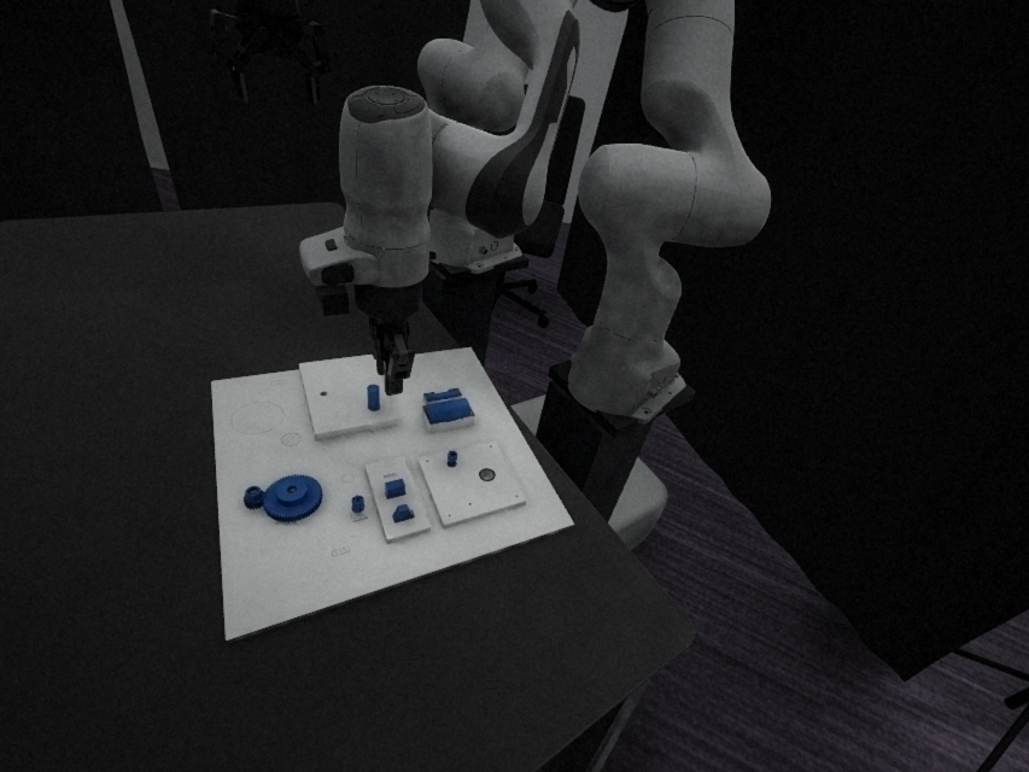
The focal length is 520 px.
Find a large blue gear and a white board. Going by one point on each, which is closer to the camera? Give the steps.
Large blue gear: at (304, 507), depth ~ 59.3 cm
White board: at (349, 451), depth ~ 67.8 cm
Comparison: 59.3 < 67.8
Closer: large blue gear
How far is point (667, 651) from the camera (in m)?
0.568
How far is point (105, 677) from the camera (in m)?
0.450
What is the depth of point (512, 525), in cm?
64.3
